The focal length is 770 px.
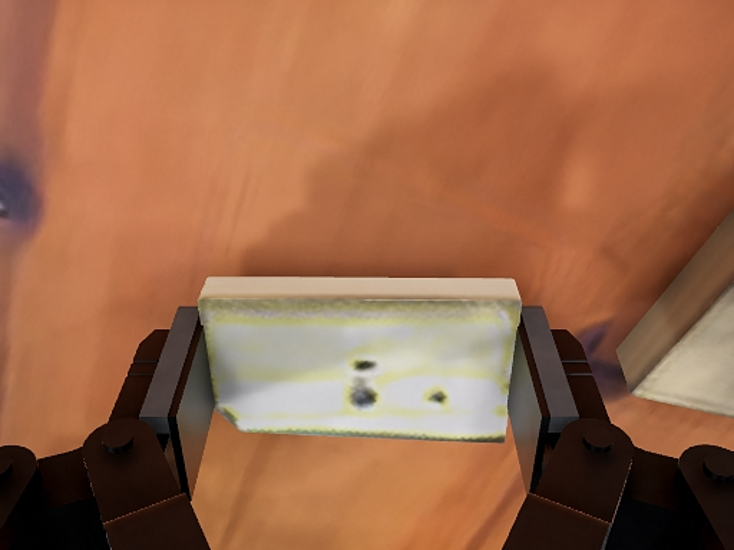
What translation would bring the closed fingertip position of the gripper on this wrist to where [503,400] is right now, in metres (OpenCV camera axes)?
(0.032, 0.013, -0.003)

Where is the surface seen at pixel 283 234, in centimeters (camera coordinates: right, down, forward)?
(-1.9, -0.9, 17.5)

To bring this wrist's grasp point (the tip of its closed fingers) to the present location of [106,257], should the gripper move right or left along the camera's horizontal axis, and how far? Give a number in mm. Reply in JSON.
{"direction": "left", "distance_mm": 58}

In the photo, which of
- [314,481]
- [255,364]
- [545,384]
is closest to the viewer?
[545,384]

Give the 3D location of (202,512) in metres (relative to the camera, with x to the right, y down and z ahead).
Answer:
(-0.048, 0.069, 0.224)

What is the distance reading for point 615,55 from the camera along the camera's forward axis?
0.502 feet

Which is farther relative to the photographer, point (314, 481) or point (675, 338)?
point (314, 481)

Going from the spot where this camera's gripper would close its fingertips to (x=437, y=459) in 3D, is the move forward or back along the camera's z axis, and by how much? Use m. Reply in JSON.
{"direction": "forward", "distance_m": 0.040}

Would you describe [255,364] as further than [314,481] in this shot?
No

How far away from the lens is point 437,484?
219 mm

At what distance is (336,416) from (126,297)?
0.189ft

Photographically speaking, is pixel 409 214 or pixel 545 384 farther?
pixel 409 214

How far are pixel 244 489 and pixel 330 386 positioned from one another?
68 millimetres

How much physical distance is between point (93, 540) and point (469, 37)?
115mm

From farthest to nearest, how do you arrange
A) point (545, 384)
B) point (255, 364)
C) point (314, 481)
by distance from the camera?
point (314, 481) > point (255, 364) > point (545, 384)

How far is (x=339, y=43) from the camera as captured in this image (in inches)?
5.96

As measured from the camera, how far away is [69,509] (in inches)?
4.95

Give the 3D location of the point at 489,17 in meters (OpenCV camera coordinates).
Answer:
(0.024, -0.050, 0.149)

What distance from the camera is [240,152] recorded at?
6.45 inches

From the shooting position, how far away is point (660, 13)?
0.488 feet

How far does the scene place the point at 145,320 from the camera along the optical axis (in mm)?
187

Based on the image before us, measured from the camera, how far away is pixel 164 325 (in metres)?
0.188

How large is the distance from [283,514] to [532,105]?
137 mm

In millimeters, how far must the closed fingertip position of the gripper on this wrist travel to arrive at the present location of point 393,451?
52

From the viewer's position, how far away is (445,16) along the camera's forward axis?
149 millimetres

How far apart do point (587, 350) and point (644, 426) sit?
0.106 ft
